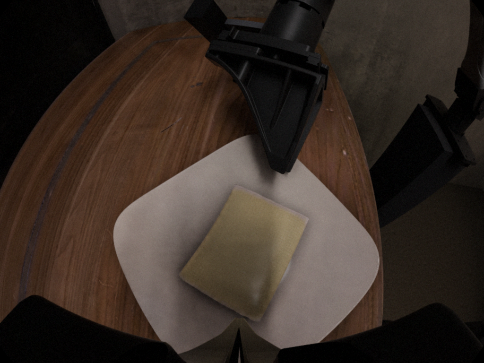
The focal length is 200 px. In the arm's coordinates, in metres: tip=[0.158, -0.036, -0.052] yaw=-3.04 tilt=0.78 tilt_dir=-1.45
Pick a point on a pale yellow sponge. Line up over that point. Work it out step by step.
Pale yellow sponge: at (244, 257)
Where the gripper would land: (241, 312)
Gap right in the picture ~ 0.003 m
Gap up in the picture ~ 0.047 m
Picture right, in the arm's axes = (cos(yaw), sin(yaw)) = (cos(-3.04), sin(-3.04)) = (-0.995, -0.101)
Picture up, in the arm's axes = (-sin(yaw), cos(yaw)) = (0.101, -0.995)
Move = gap right * picture right + gap up * picture up = 0.003 * (-0.995, -0.101) + 0.047 * (0.101, -0.995) = (0.002, -0.047) m
Goal = tip + move = (0.158, -0.036) + (0.002, -0.047) = (0.160, -0.083) m
Distance to move = sqrt(0.002**2 + (-0.047)**2) = 0.047 m
Lined up already (within 0.02 m)? 0.047 >= 0.02, so no
